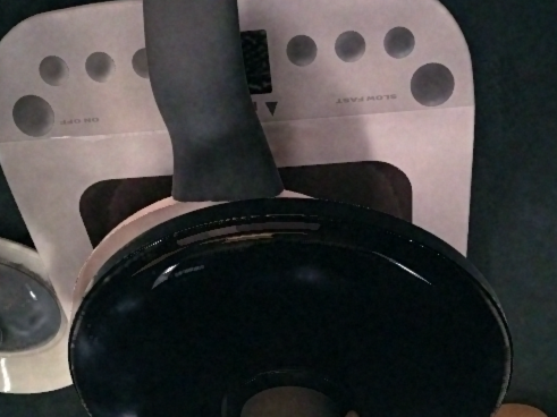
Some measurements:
> Find the distance between the point at [86, 117] and the camera. Answer in millimeters. Don't use digits.
Two hundred eight millimetres
> Does the point at [475, 205] fall at a range of less than 600 millimetres from the camera?
Yes
> I'd like the distance from the camera to the point at [256, 241]. Answer in millimeters. Don't use digits.
One hundred thirty-five millimetres
> For the log: distance between the point at [287, 82] and the point at [389, 247], in millimeters? Don't use digits.
Eighty-one millimetres
